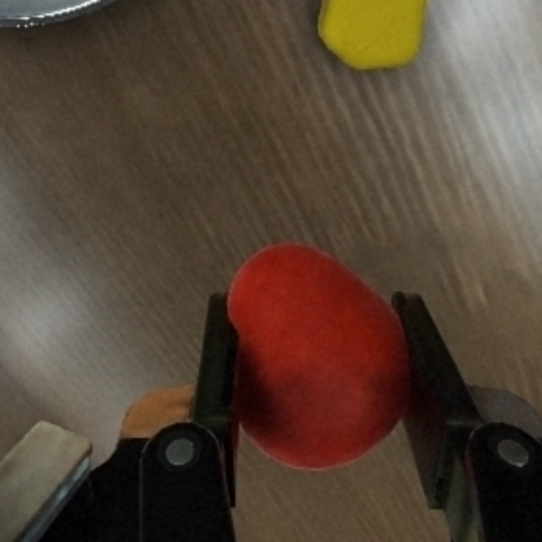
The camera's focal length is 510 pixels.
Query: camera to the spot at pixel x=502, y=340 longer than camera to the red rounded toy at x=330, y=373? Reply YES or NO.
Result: YES
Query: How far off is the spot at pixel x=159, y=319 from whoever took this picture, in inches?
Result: 8.3 in
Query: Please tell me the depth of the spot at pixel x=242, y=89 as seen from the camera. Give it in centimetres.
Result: 15.7 cm
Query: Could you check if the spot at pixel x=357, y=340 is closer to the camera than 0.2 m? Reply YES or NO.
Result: YES
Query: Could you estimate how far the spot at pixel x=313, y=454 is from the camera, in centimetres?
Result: 10.7 cm
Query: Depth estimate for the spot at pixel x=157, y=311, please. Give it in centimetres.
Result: 20.8 cm
